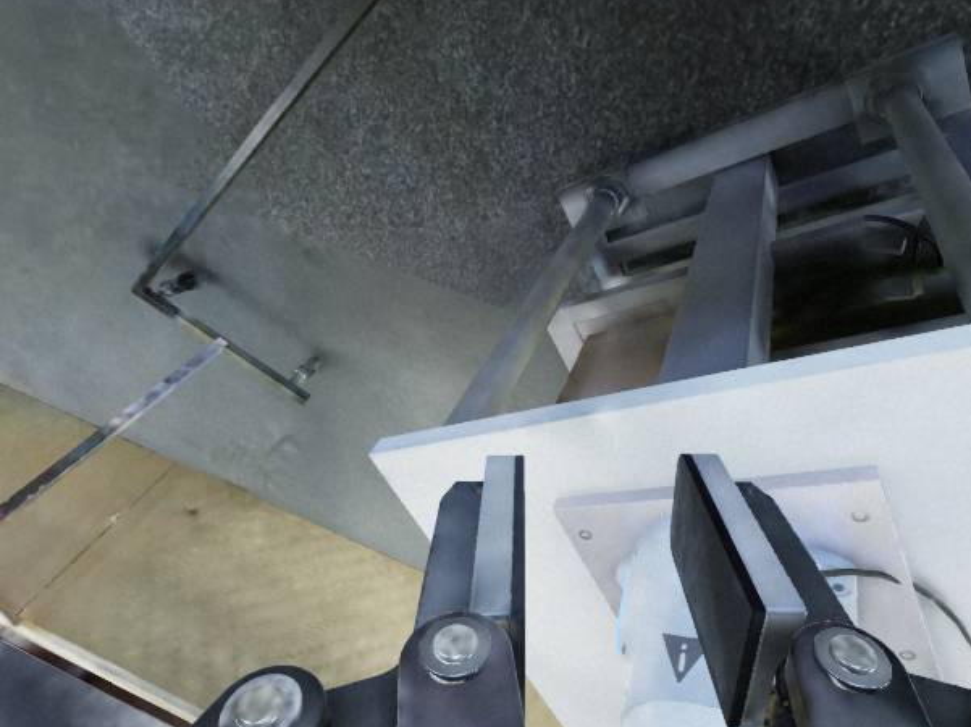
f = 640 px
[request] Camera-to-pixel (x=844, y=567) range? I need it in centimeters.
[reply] About 45.8 cm
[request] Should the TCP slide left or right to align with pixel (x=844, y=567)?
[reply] Right
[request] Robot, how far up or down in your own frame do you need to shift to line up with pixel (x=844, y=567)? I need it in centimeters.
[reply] 26.0 cm down
